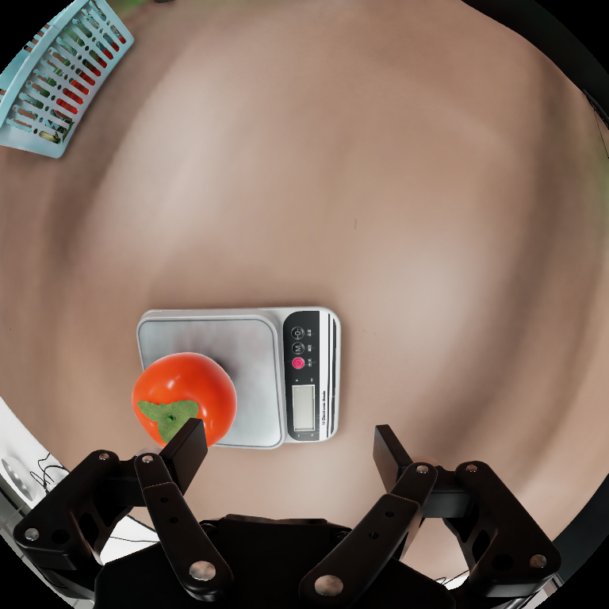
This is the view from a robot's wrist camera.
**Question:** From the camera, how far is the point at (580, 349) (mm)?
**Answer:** around 255 millimeters

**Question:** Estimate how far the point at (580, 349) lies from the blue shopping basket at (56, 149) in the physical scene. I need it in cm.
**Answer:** around 86.7 centimeters

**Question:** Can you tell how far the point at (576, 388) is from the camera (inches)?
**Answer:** around 10.4 inches

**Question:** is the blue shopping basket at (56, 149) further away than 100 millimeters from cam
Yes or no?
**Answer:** yes

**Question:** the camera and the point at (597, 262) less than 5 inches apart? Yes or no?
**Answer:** no

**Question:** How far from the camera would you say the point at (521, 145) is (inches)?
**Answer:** around 8.5 inches

